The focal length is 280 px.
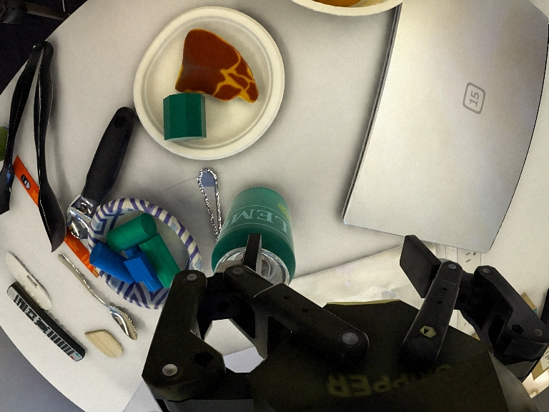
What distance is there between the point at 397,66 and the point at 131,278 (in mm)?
376

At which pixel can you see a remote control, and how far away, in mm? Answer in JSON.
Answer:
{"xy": [25, 298], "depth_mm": 361}

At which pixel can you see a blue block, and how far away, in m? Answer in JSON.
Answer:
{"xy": [139, 272], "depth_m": 0.282}

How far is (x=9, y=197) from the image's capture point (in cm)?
30.1

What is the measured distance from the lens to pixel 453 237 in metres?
0.291

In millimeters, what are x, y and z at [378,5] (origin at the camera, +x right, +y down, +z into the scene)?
(83, -161, 174)

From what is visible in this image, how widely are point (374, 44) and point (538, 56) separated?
0.235 m

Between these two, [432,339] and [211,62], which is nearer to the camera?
[432,339]

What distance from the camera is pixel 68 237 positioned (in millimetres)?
320

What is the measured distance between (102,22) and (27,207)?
0.288 metres

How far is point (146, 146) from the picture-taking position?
279mm

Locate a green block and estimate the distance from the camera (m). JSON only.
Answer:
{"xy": [189, 119], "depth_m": 0.229}

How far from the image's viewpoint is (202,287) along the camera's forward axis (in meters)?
0.104

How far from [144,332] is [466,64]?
565 millimetres

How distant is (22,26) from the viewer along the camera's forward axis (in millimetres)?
775

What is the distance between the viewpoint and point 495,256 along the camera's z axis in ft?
1.076

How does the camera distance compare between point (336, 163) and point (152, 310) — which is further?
point (152, 310)

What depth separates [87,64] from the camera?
24.2 centimetres

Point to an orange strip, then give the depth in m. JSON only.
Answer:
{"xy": [33, 187], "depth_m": 0.293}

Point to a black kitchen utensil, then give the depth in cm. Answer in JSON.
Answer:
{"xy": [42, 101], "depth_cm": 23.3}

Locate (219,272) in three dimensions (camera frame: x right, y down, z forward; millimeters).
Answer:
(-25, 30, 122)

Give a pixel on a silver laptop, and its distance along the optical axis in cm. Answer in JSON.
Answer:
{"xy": [472, 166], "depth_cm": 26.0}

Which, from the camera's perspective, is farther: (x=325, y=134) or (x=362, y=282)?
(x=362, y=282)
